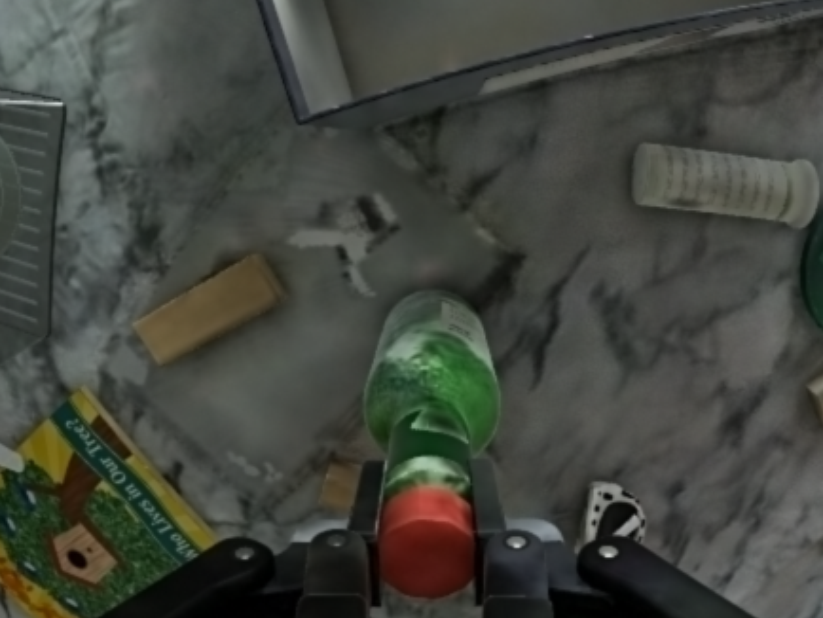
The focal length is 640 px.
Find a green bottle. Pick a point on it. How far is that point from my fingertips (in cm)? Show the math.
Where the fingertips would meet: at (428, 491), depth: about 16.7 cm
Green bottle: at (437, 385), depth: about 19.9 cm
Ahead = object depth - fingertip depth = 19.9 - 16.7 = 3.2 cm
Right of the fingertips: about 0.2 cm
Down from the fingertips: about -2.5 cm
Total distance = sqrt(ahead^2 + right^2 + down^2) = sqrt(3.2^2 + 0.2^2 + (-2.5)^2) = 4.1 cm
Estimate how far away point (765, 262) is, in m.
0.303
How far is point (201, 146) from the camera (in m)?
0.292
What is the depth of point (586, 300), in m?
0.309
